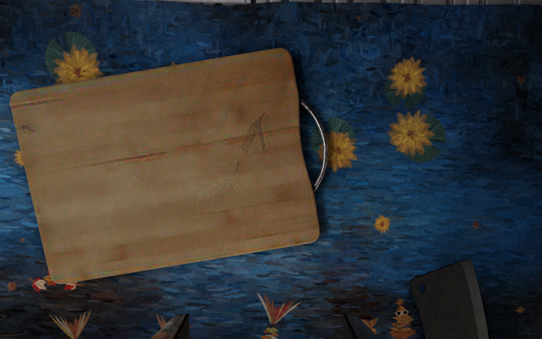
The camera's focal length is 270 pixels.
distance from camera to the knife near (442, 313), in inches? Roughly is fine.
14 in
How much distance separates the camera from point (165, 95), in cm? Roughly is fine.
31 cm
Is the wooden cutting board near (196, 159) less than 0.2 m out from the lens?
no
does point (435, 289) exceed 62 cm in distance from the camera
no
